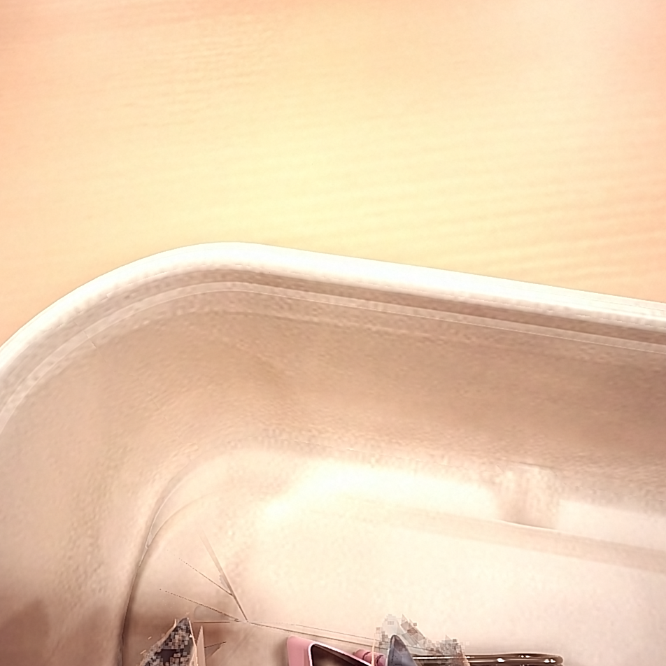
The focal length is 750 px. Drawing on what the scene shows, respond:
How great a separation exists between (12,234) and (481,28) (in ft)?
0.430

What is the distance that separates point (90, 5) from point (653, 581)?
0.197 metres

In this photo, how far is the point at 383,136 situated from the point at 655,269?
0.072 metres

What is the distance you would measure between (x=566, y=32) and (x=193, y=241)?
0.366 ft

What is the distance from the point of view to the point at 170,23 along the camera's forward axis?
20.1 centimetres

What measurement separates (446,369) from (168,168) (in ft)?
0.311

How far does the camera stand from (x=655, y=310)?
0.366ft

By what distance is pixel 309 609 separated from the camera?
0.146m

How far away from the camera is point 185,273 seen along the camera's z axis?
117mm

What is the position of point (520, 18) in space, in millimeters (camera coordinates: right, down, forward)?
(50, -83, 198)

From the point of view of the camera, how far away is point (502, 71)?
193mm

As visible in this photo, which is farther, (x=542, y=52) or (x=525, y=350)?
(x=542, y=52)

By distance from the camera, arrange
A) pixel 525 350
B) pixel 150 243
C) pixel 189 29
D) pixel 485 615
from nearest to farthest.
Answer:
pixel 525 350
pixel 485 615
pixel 150 243
pixel 189 29

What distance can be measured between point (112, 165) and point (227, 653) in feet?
0.384

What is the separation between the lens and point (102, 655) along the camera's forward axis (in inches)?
5.56

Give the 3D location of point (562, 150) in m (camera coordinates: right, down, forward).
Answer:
(0.056, -0.045, 0.184)

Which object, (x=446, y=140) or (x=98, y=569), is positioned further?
(x=446, y=140)

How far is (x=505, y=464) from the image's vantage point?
0.153 metres

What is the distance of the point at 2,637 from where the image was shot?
0.389ft

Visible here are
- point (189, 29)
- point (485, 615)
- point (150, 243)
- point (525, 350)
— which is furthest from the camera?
point (189, 29)

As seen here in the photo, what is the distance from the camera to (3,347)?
115mm

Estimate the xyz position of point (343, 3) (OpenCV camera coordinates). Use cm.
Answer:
(0.3, -8.9, 20.1)

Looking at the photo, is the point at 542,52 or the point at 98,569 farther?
the point at 542,52
